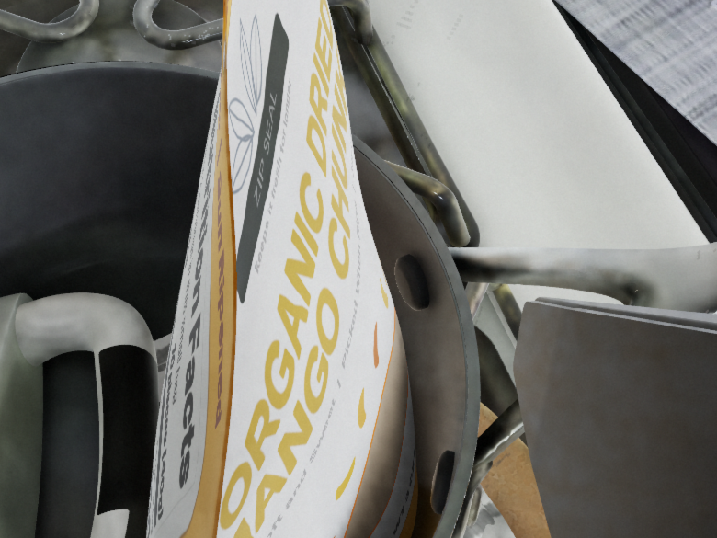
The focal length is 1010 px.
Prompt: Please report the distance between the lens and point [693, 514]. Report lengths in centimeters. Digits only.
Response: 7.0

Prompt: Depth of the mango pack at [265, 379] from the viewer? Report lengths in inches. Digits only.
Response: 5.3

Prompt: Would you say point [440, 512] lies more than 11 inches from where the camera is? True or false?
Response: False.

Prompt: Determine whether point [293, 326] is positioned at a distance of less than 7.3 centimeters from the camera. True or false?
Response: False.

